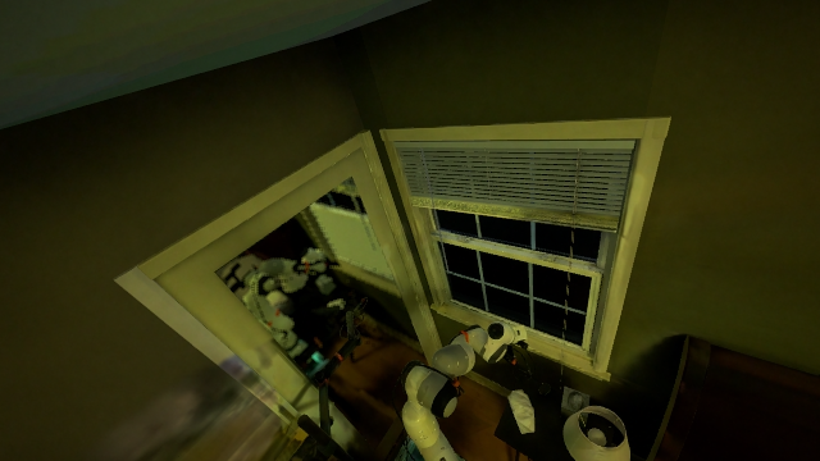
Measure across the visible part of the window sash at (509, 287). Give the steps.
Actual span ~ 82.7 cm
Edges: (439, 269), (596, 311)
Apparent span = sqrt((596 - 439)**2 + (311 - 269)**2) = 163 px
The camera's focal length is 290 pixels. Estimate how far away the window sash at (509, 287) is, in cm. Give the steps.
Distance from the camera = focal length * actual span / apparent span = 290 * 82.7 / 163 = 147.1 cm
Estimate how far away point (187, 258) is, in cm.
91.6
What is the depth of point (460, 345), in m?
1.087
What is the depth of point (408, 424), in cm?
95.5
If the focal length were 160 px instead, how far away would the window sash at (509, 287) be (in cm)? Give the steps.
Distance from the camera = focal length * actual span / apparent span = 160 * 82.7 / 163 = 81.2 cm
